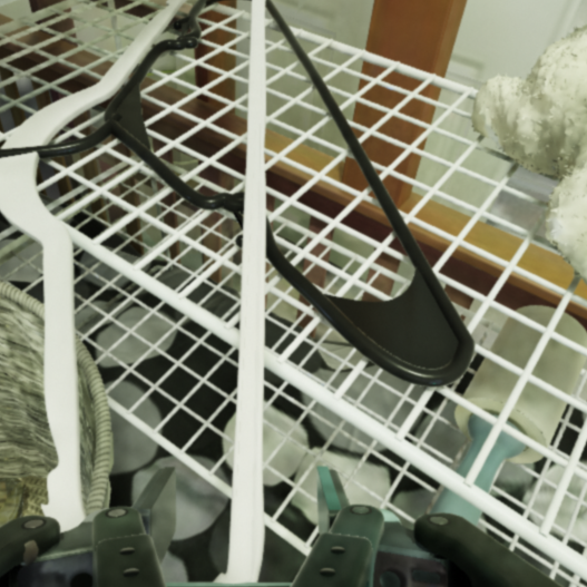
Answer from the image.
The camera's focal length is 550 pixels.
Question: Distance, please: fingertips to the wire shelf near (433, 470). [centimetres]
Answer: Around 6.6 cm to the wire shelf near (433, 470).

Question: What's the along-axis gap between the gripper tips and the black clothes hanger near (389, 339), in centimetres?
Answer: The black clothes hanger near (389, 339) is 3.2 cm ahead.

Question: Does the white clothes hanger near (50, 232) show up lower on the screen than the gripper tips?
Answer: No.

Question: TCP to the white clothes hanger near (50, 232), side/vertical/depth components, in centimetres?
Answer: 9.3 cm to the left, 9.6 cm up and 6.6 cm forward, gripper frame.

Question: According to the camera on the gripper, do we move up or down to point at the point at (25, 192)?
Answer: Needs to go up.

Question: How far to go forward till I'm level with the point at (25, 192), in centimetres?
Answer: 8.5 cm more.

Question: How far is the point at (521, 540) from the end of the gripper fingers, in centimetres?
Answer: Close to 43.4 cm.

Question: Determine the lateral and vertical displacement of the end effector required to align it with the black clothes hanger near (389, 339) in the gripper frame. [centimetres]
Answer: Move 5.5 cm to the right and 5.1 cm up to align with the black clothes hanger near (389, 339).

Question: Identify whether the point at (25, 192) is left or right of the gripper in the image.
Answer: Left, no doubt.

